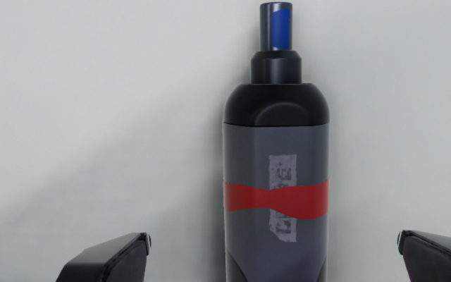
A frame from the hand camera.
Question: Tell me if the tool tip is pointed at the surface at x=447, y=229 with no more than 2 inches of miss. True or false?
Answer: false

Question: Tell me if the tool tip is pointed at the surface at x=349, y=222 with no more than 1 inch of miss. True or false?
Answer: false

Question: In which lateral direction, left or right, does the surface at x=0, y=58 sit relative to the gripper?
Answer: left

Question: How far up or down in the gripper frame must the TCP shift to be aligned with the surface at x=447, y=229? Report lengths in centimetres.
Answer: 3.9 down

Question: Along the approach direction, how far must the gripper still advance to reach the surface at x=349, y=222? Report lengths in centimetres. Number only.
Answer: 5.9

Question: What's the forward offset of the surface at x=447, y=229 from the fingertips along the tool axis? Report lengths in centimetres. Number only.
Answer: 6.1

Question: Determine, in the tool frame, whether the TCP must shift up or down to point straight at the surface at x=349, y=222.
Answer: down

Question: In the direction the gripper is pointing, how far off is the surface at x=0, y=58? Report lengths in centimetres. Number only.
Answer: 6.4

